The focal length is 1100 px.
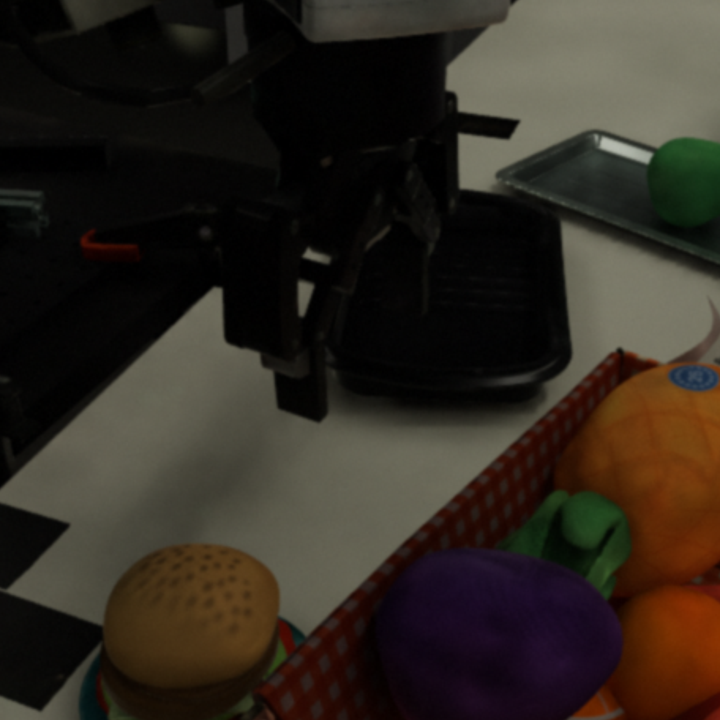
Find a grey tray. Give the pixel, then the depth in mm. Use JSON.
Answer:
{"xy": [585, 168], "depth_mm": 922}

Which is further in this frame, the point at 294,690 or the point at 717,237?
the point at 717,237

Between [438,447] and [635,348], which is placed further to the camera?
[635,348]

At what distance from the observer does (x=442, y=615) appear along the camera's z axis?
13.59 inches

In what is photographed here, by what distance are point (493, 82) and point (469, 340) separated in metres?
0.483

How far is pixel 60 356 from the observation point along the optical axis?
68.9 cm

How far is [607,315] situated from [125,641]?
42.4cm

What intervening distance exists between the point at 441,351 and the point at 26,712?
0.331m

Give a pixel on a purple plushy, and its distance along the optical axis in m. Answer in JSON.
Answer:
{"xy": [540, 629], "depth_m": 0.342}

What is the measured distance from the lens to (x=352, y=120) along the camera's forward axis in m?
0.393

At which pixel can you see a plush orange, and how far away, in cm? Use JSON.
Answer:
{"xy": [681, 632], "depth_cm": 39.3}

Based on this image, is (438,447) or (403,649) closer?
(403,649)

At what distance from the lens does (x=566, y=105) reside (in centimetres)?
104.8

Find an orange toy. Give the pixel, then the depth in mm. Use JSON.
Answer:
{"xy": [649, 495], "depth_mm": 414}

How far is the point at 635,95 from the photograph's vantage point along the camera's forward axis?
107.1 centimetres

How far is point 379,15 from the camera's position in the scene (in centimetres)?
32.2

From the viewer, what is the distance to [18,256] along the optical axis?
771mm

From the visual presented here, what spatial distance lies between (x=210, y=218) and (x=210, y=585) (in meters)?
0.373

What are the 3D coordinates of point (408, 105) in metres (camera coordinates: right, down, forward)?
(0.017, -0.091, 0.398)

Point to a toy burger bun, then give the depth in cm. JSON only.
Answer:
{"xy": [188, 599], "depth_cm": 41.9}

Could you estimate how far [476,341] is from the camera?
2.277 ft

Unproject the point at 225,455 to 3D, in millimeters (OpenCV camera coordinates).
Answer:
(-73, 52, 604)
